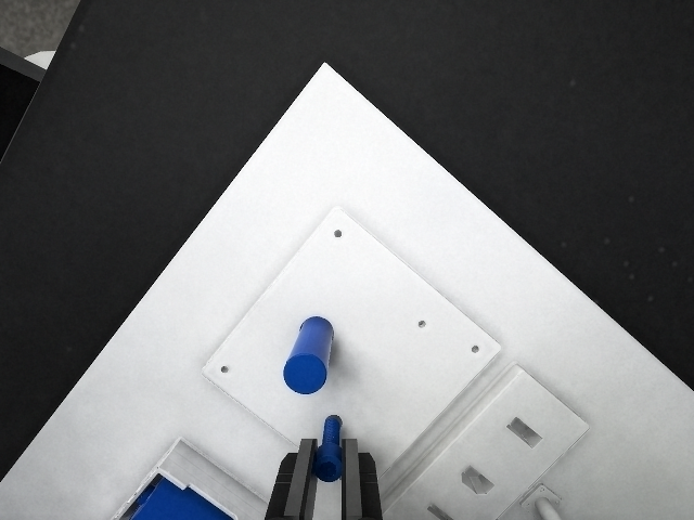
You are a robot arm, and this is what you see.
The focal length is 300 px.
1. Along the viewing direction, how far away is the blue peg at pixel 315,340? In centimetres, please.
12.1 centimetres.
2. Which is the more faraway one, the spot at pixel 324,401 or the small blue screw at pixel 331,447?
The spot at pixel 324,401.
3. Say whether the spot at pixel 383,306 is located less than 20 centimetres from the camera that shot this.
Yes.
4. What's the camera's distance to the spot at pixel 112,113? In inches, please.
5.9 inches.
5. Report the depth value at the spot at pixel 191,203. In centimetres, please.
15.6 centimetres.
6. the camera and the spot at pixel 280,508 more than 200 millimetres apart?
No.
